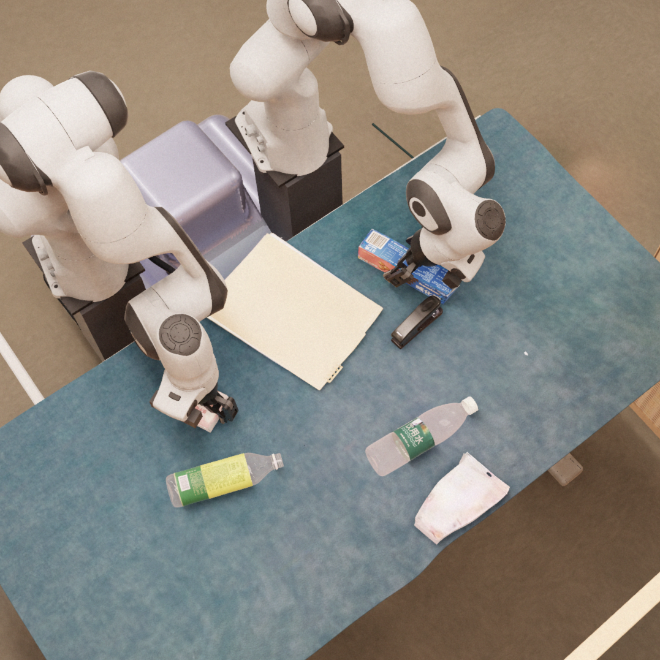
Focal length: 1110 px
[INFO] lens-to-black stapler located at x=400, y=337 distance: 2.12 meters
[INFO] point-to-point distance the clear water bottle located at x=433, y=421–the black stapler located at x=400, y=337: 0.19 meters
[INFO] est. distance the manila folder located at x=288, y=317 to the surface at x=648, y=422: 1.11 meters
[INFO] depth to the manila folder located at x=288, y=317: 2.18 meters
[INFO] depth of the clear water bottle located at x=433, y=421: 2.02 meters
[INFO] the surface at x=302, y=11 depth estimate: 1.70 meters
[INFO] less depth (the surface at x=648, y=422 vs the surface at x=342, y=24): the surface at x=342, y=24
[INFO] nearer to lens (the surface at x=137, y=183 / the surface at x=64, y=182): the surface at x=64, y=182
